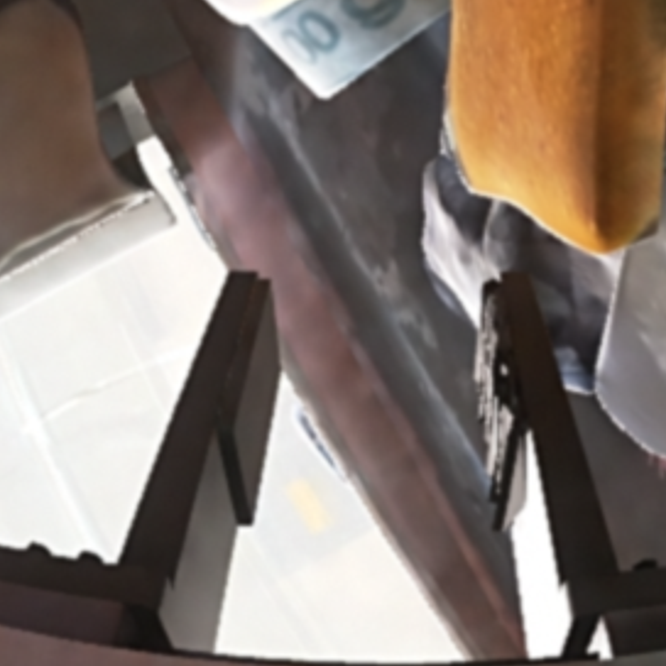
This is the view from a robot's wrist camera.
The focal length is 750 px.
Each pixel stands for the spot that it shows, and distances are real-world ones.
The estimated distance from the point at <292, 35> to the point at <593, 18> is 144 millimeters.
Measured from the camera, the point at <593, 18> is 138 millimeters away.
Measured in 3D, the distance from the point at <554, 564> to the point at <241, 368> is 65 millimeters.
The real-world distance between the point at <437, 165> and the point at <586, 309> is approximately 105 millimeters.
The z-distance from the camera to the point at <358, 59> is 251 millimeters.
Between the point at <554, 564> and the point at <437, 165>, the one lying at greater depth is the point at <437, 165>.
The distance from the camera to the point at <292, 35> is 257 millimeters.
